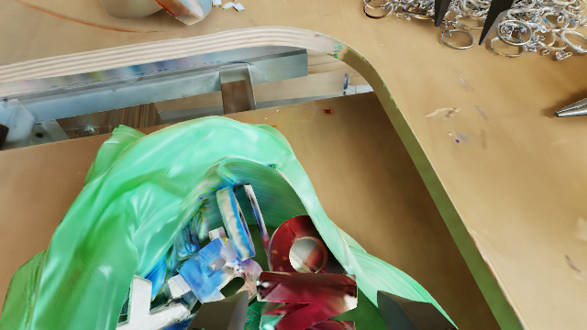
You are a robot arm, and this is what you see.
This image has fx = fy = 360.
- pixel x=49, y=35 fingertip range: 311 mm
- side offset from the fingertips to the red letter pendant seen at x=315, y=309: 2 mm to the right
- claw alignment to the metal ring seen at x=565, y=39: 183 mm to the right, 148 mm up
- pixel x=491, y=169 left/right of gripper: Right
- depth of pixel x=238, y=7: 318 mm
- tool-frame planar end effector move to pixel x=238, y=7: 56 mm to the left, 197 mm up
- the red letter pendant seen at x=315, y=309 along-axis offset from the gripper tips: 10 mm
